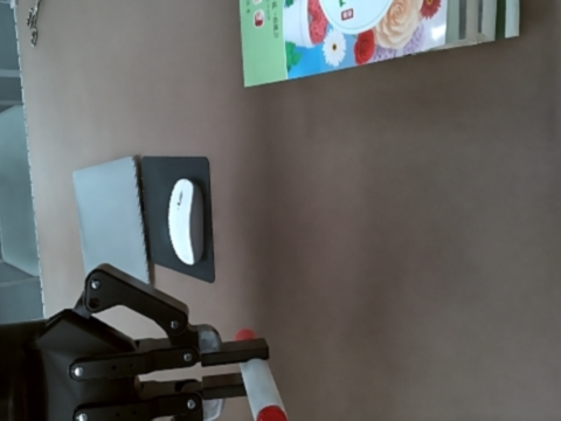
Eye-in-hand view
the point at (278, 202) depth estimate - 25in
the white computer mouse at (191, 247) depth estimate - 29in
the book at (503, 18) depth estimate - 15in
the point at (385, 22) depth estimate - 16in
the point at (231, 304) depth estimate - 29in
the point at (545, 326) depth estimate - 16in
